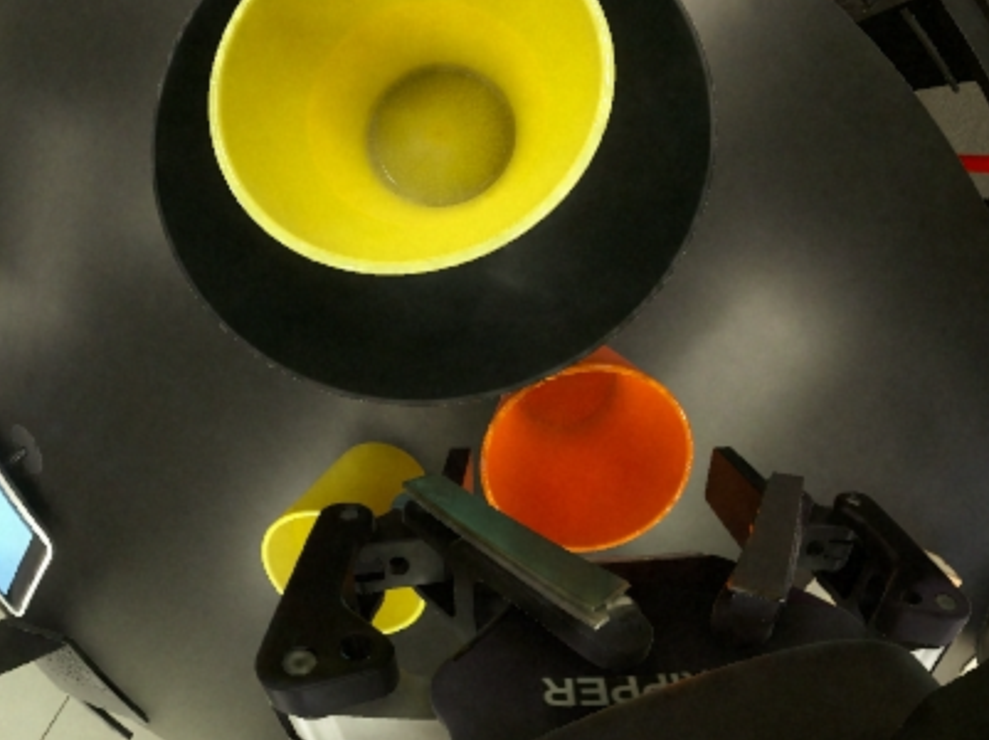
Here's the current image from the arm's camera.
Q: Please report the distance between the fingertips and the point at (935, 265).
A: 27.6 cm.
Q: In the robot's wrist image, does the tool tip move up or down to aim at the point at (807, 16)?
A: Up.
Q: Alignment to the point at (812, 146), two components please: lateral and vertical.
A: Right 13.3 cm; up 14.4 cm.
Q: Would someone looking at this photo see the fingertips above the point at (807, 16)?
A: No.
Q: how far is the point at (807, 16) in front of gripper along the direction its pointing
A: 5.2 cm.
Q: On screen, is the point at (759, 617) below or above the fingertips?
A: Below.
